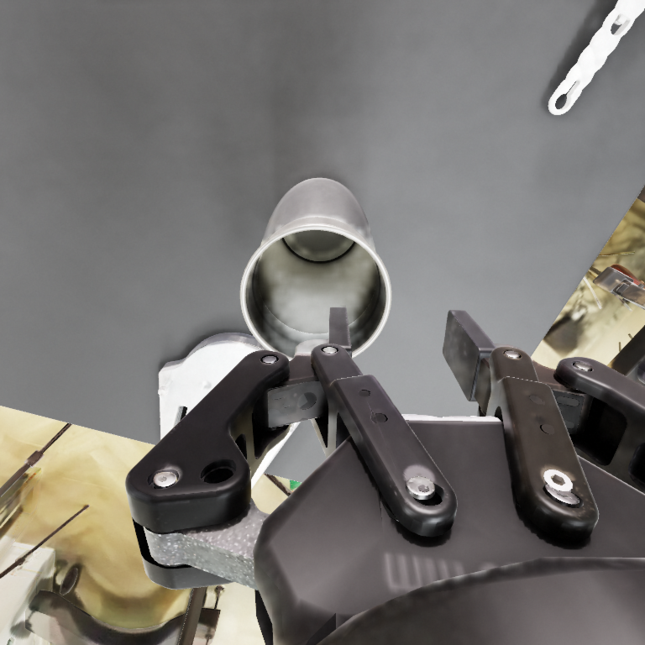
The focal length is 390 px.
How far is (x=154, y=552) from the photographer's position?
77 millimetres

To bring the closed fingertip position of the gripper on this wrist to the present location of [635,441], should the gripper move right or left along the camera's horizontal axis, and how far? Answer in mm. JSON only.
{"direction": "right", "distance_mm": 50}

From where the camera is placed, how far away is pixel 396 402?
0.521 meters

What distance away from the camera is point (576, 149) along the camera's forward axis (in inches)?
15.32

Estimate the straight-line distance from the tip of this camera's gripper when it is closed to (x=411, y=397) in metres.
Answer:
0.372

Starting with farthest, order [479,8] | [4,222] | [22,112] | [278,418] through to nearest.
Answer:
1. [4,222]
2. [22,112]
3. [479,8]
4. [278,418]

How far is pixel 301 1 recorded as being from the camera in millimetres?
340

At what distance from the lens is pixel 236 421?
9.4cm

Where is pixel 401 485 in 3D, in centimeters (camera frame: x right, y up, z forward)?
(1.4, -2.9, 6.9)

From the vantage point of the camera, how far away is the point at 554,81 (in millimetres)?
365

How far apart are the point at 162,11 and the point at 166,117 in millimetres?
84

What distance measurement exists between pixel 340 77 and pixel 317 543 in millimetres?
401

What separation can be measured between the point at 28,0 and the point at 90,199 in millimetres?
168

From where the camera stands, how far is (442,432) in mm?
91

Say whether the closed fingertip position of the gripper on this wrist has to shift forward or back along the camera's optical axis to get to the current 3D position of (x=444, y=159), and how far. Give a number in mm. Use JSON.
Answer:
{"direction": "forward", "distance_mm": 224}

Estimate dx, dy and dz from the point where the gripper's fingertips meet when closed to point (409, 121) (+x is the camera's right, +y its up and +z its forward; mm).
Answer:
(54, 199, 209)

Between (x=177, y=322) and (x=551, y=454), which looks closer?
(x=551, y=454)

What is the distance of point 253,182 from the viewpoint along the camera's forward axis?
40.3 centimetres

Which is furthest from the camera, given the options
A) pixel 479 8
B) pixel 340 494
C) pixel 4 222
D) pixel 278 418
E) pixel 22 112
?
pixel 4 222

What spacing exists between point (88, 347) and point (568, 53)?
23.75 inches

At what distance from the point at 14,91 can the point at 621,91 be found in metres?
0.578

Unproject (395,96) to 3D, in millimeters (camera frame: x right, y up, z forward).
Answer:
(70, 216, 370)

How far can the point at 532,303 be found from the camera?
1.509 feet

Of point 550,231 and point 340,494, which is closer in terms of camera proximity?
point 340,494

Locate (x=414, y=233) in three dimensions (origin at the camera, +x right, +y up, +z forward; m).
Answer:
(0.101, 0.097, 0.425)

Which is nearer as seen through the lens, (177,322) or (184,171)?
(184,171)

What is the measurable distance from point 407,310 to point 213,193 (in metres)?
0.255
